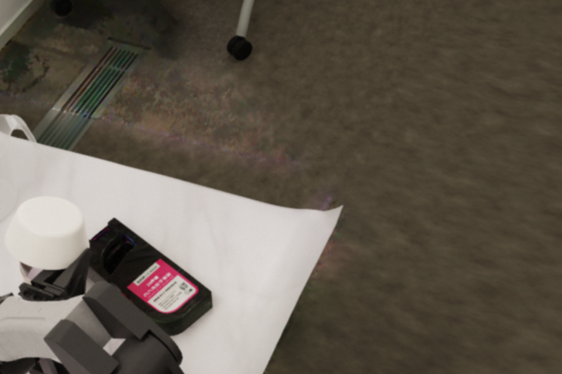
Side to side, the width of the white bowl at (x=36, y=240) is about 0.11 m.
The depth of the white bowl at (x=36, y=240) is 1.34 m.
